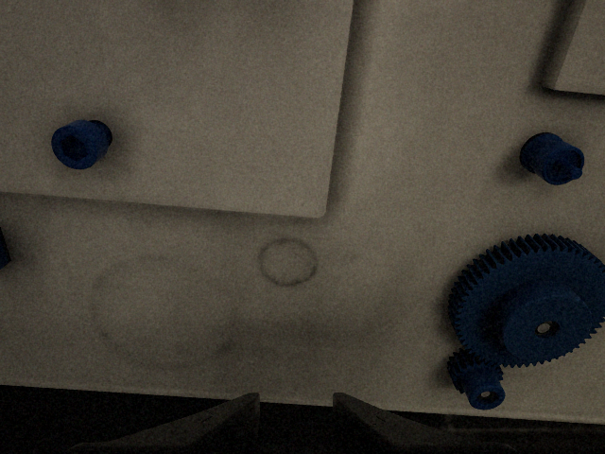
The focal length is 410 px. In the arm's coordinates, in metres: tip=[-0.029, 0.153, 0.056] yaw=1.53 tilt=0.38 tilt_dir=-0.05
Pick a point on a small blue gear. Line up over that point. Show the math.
Small blue gear: at (476, 381)
Going straight down, the gripper lands at: (297, 339)
Gap right in the image: about 0.076 m
Gap up in the image: about -0.007 m
Image right, in the arm's axes = (cos(yaw), sin(yaw)) = (cos(1.53), sin(1.53)) = (0.041, 0.999)
Image up, in the arm's axes = (-sin(yaw), cos(yaw)) = (-0.999, 0.041)
Move = gap right * image right + gap up * image up = 0.076 * (0.041, 0.999) + (-0.007) * (-0.999, 0.041) = (0.010, 0.076) m
New position = tip + move = (-0.029, 0.153) + (0.010, 0.076) = (-0.019, 0.229) m
Length of the move = sqrt(0.010^2 + 0.076^2) = 0.077 m
Lined up before the move (within 0.02 m)? 0.077 >= 0.02, so no
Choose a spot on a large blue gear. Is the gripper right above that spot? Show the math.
Large blue gear: at (535, 279)
Going straight down, the gripper lands at: (297, 339)
Gap right in the image: about 0.092 m
Gap up in the image: about 0.042 m
Image right, in the arm's axes = (cos(yaw), sin(yaw)) = (cos(1.53), sin(1.53)) = (0.041, 0.999)
Image up, in the arm's axes = (-sin(yaw), cos(yaw)) = (-0.999, 0.041)
Move = gap right * image right + gap up * image up = 0.092 * (0.041, 0.999) + 0.042 * (-0.999, 0.041) = (-0.038, 0.094) m
New position = tip + move = (-0.029, 0.153) + (-0.038, 0.094) = (-0.067, 0.247) m
Length of the move = sqrt((-0.038)^2 + 0.094^2) = 0.101 m
Lined up (within 0.02 m)? 0.101 >= 0.02, so no
